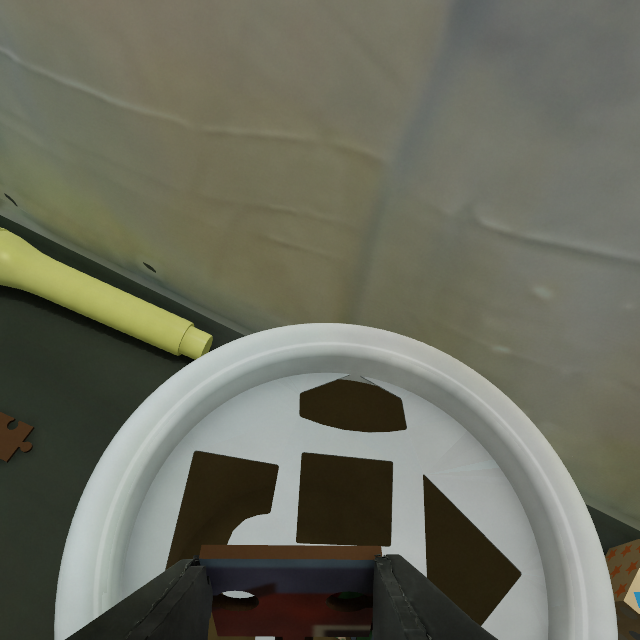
In camera coordinates, the yellow toy microphone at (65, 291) has a depth of forty-three centimetres.
Moving straight along its axis, the tool tip reaches the level of the white shape sorter at (468, 450) after eleven centimetres.
The yellow toy microphone is positioned to the gripper's left.
The lateral offset of the white shape sorter at (468, 450) from the gripper fingertips is six centimetres right.
